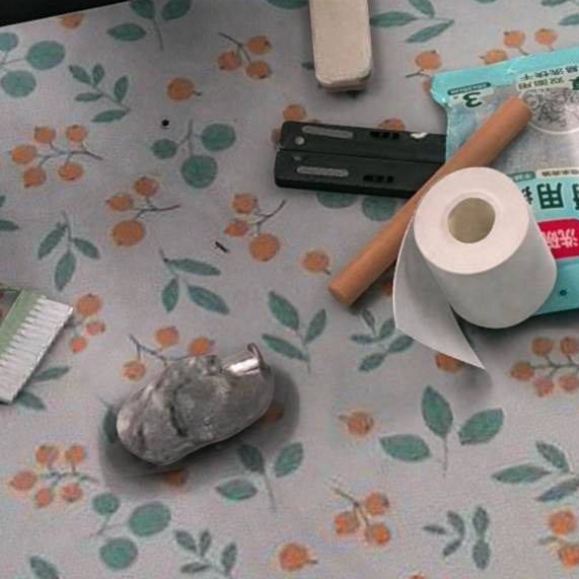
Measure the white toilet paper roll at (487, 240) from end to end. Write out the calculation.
Real span ≈ 15.4 cm
Opposite edges: (440, 351), (513, 181)
Span in pixels = √((513 - 440)² + (351 - 181)²) = 185 px
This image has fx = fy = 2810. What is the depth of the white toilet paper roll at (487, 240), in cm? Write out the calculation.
Distance = focal length · real span / span in pixels = 2810 · 15.4 / 185 = 233.9 cm
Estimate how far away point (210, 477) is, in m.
2.348
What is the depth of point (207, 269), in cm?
244.6
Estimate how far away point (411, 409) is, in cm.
237.3
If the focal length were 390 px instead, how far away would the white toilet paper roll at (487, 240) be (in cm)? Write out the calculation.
Distance = focal length · real span / span in pixels = 390 · 15.4 / 185 = 32.5 cm
